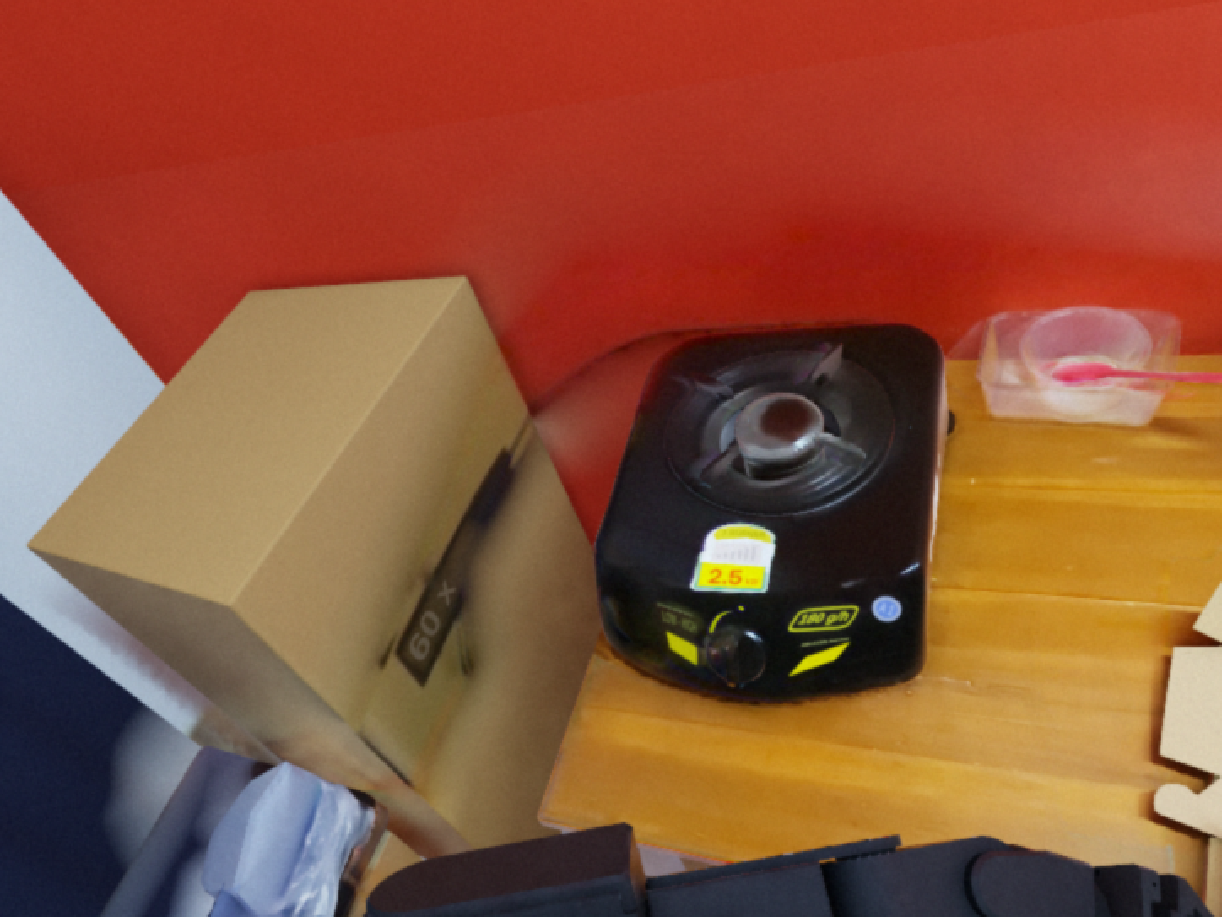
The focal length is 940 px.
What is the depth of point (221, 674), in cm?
124.0
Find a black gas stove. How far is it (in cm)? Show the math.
Pixel: (660, 591)
Edges: (613, 484), (936, 525)
Size in the image = sqrt((936 - 613)^2 + (525 - 484)^2) = 326 px
Physical size: about 30.5 cm
Distance from the camera = focal length * physical size / size in the image = 940 * 30.5 / 326 = 87.9 cm
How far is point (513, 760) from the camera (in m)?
1.506
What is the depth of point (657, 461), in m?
0.959
